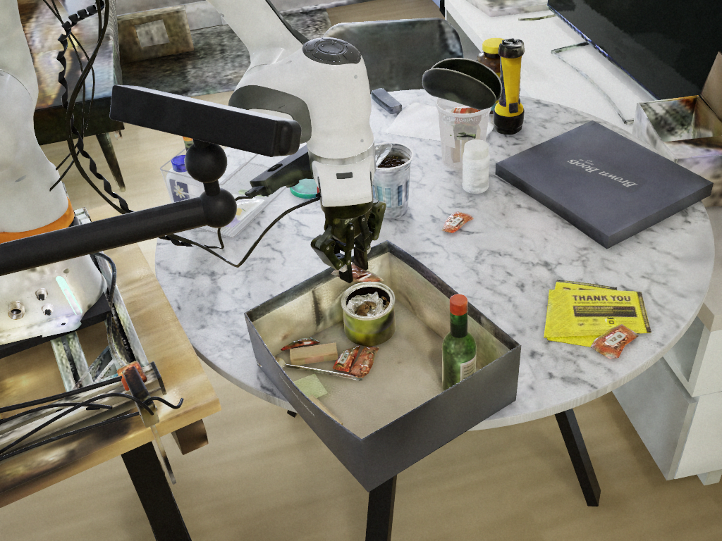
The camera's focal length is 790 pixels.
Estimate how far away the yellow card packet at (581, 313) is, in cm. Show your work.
Actual size ≈ 15.9 cm
Endpoints: (546, 313), (646, 313)
Size in the image = 646 − 546 = 100 px
Distance = focal length × actual size / size in the image = 790 × 15.9 / 100 = 125.6 cm
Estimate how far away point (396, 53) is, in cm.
222.2
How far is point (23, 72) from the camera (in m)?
1.05
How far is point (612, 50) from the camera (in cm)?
217.3
